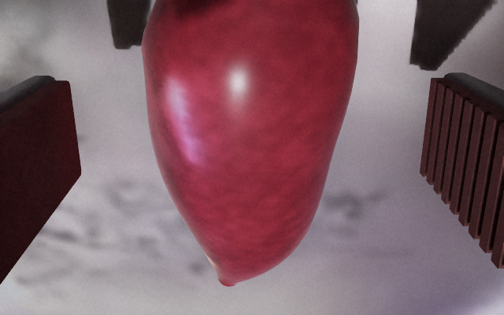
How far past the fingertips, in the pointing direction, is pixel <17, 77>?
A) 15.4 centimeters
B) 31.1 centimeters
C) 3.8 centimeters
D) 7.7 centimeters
C
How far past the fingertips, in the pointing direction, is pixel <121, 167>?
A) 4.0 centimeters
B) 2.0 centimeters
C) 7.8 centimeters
A
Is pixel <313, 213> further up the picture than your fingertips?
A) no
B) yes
A
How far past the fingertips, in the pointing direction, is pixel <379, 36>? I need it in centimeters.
2.5 centimeters
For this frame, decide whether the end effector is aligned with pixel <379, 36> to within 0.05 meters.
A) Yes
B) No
A
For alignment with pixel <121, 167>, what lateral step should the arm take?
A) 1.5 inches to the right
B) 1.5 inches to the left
B
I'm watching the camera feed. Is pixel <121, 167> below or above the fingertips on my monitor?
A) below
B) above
A
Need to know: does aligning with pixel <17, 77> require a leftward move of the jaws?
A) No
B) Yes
B
